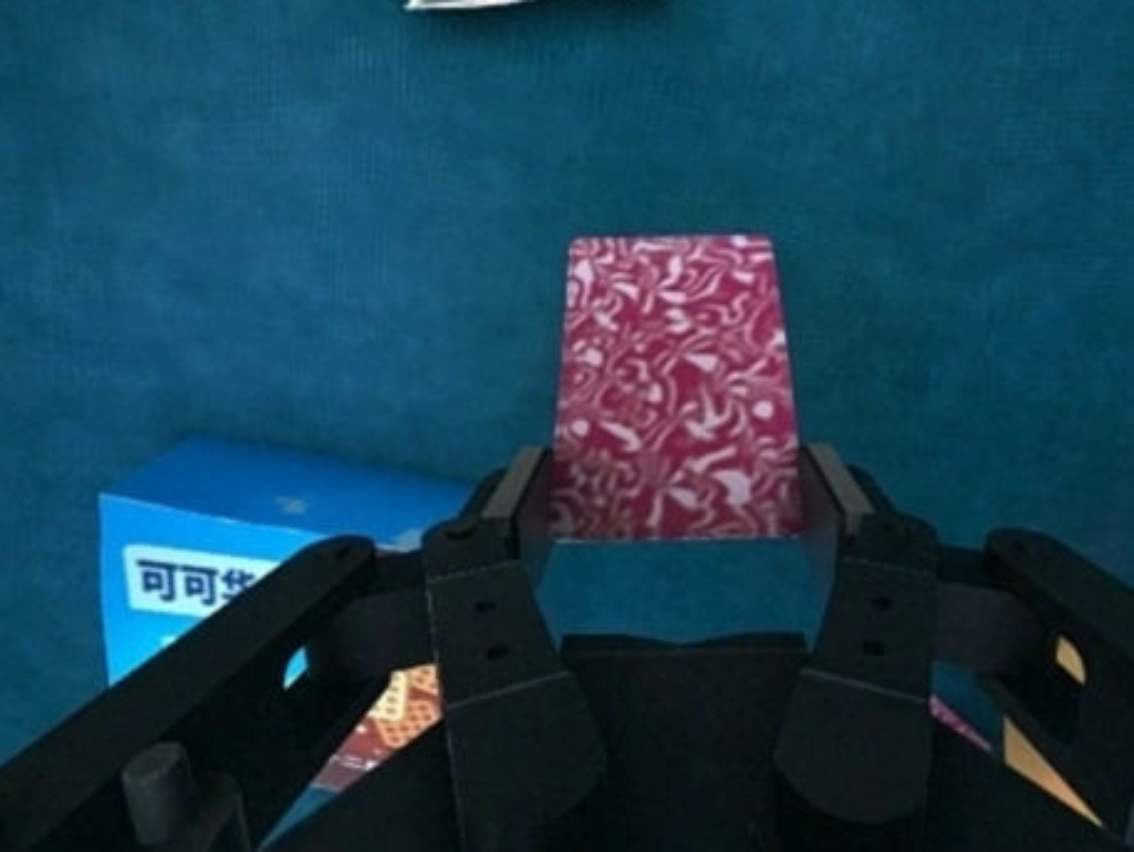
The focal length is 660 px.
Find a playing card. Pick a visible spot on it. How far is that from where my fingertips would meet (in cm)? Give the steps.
Where the fingertips would meet: pixel (675, 491), depth ~ 15.0 cm
Playing card: pixel (709, 345), depth ~ 16.8 cm
Ahead = object depth - fingertip depth = 16.8 - 15.0 = 1.8 cm
Right of the fingertips ~ 0.9 cm
Down from the fingertips ~ -3.3 cm
Total distance = sqrt(ahead**2 + right**2 + down**2) = sqrt(1.8**2 + 0.9**2 + (-3.3)**2) = 3.9 cm
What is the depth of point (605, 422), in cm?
15.7
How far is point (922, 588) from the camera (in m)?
0.08
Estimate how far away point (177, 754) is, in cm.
6.5
